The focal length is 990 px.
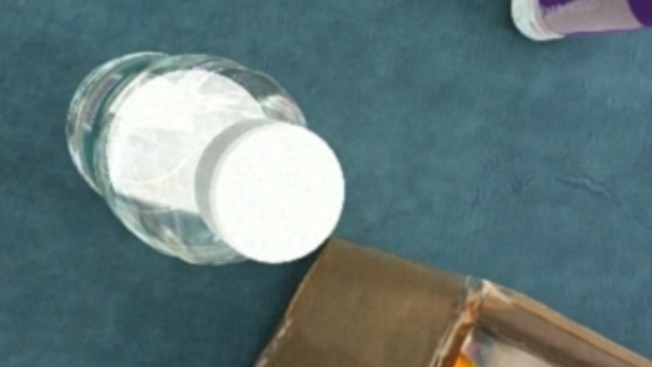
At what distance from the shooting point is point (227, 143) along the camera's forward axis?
227 mm

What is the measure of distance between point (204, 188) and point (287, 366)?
0.708ft

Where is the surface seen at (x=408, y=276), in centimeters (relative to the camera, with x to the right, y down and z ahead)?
(3.0, 3.4, 37.2)

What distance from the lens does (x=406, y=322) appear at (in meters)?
0.357

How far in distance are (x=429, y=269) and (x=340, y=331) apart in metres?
0.060

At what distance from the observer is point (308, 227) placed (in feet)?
0.759

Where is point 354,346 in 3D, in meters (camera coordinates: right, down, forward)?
(0.010, 0.062, 0.385)

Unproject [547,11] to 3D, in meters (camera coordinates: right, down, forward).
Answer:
(0.103, -0.080, 0.463)

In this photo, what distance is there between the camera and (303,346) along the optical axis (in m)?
0.427

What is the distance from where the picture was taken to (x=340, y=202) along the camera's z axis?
23.3 centimetres

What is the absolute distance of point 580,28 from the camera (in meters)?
0.451

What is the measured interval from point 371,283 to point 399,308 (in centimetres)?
3.2

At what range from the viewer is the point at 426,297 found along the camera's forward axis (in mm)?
353

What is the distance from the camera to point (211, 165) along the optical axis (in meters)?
0.227

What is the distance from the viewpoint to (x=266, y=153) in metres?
0.226

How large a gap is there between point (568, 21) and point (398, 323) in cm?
17.5
